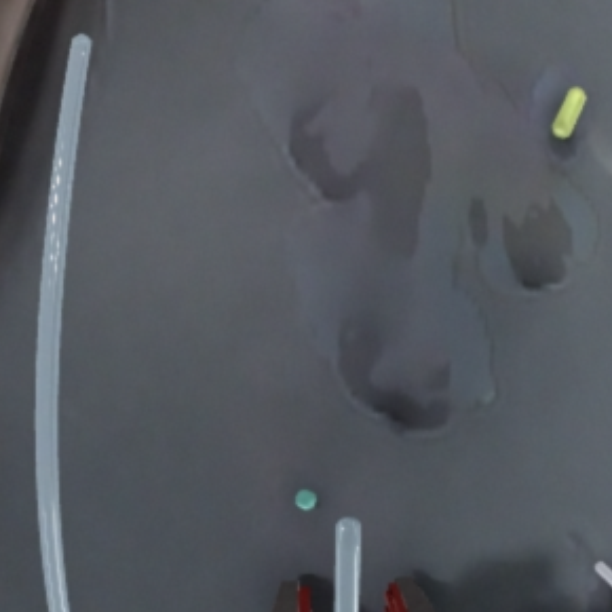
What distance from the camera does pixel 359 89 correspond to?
0.144 metres

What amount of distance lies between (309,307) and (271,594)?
3.43 inches

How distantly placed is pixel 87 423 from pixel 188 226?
65 mm

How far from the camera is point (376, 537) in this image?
138mm

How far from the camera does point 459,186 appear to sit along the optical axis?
0.468 feet

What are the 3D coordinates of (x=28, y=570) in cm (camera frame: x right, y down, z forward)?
(-9.1, 8.9, 13.7)

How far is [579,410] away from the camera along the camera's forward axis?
0.458 ft

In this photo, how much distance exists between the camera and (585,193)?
5.62 inches

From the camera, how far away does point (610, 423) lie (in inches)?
5.49

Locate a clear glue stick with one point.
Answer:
(68, 106)

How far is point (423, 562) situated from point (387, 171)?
0.116 meters

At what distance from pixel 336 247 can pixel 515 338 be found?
5.9 centimetres

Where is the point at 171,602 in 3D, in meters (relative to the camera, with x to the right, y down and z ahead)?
(-0.041, 0.092, 0.137)

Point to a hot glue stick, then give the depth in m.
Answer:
(345, 534), 0.130 m

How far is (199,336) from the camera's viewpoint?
14.1cm

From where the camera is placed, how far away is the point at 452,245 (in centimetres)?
14.2
